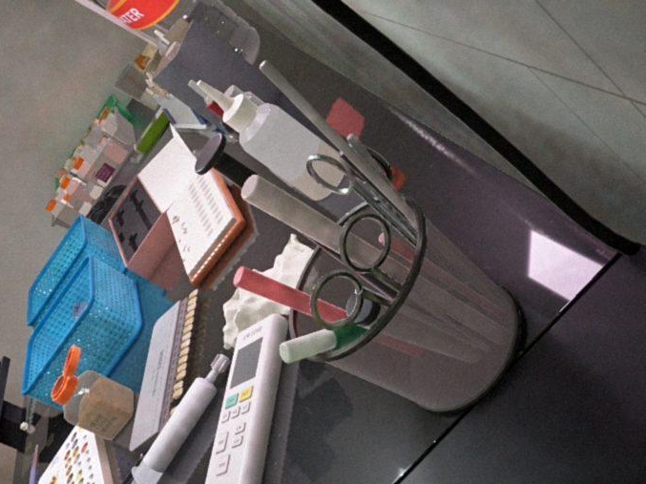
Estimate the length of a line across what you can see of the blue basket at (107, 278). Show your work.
Physical size ≈ 16.4 cm
Opposite edges: (38, 399), (125, 276)
Apparent size = sqrt((125 - 38)^2 + (399 - 276)^2) = 151 px
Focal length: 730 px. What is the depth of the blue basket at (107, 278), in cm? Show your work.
Distance from the camera = focal length * physical size / apparent size = 730 * 16.4 / 151 = 79.3 cm
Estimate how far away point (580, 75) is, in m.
0.340
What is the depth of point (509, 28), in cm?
35.4
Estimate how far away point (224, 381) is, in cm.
54.1
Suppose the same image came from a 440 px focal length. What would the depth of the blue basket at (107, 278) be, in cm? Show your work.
Distance from the camera = focal length * physical size / apparent size = 440 * 16.4 / 151 = 47.8 cm
